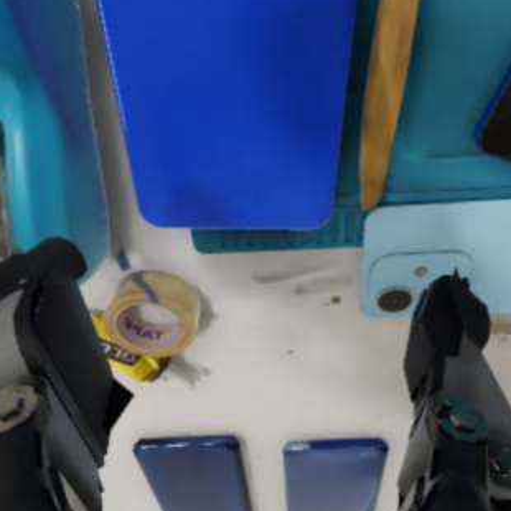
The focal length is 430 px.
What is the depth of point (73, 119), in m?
0.149
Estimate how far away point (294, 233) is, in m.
0.200
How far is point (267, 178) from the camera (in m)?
0.158
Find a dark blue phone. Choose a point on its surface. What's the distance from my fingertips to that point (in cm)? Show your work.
Where the fingertips would meet: pixel (259, 278), depth ≈ 13.2 cm
Dark blue phone: pixel (330, 498), depth ≈ 34.5 cm
Ahead = object depth - fingertip depth = 34.5 - 13.2 = 21.3 cm
Right of the fingertips ≈ 4.9 cm
Down from the fingertips ≈ 19.0 cm
Straight-line distance = √(ahead² + right² + down²) = √(21.3² + 4.9² + 19.0²) = 29.0 cm
